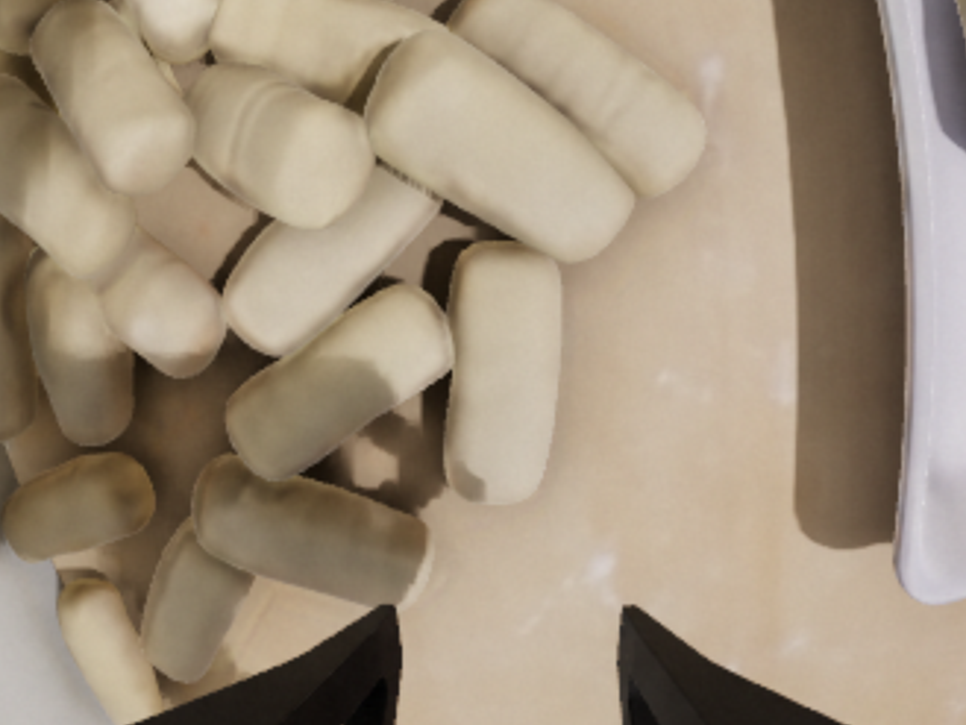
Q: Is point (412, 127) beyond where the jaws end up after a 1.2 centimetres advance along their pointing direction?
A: Yes
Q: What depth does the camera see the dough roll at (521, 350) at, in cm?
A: By my estimate, the dough roll at (521, 350) is 15.0 centimetres from the camera.
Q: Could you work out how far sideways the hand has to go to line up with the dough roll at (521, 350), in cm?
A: The left/right displacement of the dough roll at (521, 350) relative to the tool tip is 0.2 centimetres right.
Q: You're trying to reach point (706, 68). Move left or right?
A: With the gripper as reference, point (706, 68) sits to the right.
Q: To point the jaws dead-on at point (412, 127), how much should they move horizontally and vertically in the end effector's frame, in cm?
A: To point right at point (412, 127), I need to shift 1.8 centimetres left and 9.2 centimetres up.
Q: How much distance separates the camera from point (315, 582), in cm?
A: From the viewpoint of this photo, point (315, 582) is 17.1 centimetres away.
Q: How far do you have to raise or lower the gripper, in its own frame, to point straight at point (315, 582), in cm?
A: The up/down offset of point (315, 582) from the tool axis, in the tool frame, is 2.1 centimetres down.
